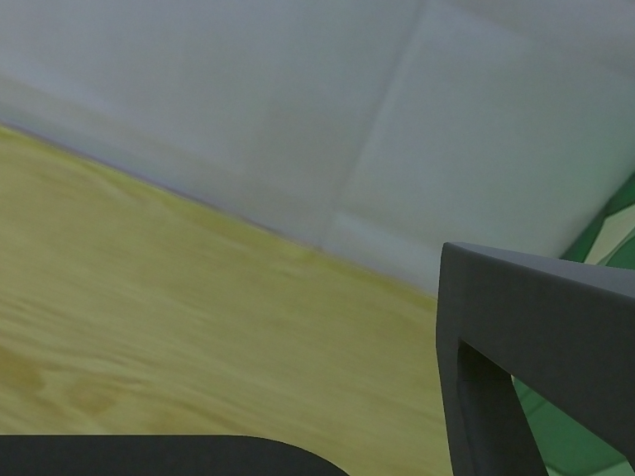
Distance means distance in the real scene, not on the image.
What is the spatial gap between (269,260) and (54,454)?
0.645 metres

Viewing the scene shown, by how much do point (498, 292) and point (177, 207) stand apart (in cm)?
61.3

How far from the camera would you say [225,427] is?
0.582m

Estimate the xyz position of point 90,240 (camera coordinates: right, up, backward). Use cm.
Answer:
(-16.2, -0.2, -64.3)

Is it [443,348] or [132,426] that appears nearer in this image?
[443,348]

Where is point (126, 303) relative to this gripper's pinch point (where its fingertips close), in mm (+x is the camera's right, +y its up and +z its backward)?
(-115, -38, -506)

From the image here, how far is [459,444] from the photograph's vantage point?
99mm

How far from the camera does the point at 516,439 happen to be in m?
0.094

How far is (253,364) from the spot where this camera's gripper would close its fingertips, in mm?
510

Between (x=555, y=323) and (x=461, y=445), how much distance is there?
0.035 metres

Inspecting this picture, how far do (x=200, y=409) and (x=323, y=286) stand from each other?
141mm

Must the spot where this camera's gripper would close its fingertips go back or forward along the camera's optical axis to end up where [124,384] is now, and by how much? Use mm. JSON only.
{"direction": "forward", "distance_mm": 469}

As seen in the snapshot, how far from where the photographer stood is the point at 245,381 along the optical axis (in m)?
0.606

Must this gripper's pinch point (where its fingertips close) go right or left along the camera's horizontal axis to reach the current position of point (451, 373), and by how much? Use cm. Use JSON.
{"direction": "right", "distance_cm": 3.1}

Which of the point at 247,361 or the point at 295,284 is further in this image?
the point at 295,284

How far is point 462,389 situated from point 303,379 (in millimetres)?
527

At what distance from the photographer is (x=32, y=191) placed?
2.152ft

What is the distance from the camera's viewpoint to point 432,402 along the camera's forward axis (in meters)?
0.635

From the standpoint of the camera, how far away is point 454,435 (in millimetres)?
101

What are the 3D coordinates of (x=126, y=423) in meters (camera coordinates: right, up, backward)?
(-0.120, -0.116, -0.565)

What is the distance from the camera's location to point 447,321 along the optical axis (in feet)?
0.347

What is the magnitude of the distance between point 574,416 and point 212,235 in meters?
0.619

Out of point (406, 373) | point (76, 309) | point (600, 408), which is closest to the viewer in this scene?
point (600, 408)

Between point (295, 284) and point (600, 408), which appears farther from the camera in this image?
point (295, 284)

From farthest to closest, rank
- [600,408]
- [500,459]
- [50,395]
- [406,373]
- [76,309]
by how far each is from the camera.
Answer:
[406,373]
[76,309]
[50,395]
[500,459]
[600,408]

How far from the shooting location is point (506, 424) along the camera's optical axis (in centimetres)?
9.6

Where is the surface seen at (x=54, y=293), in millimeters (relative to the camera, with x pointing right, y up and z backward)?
(-177, -38, -608)
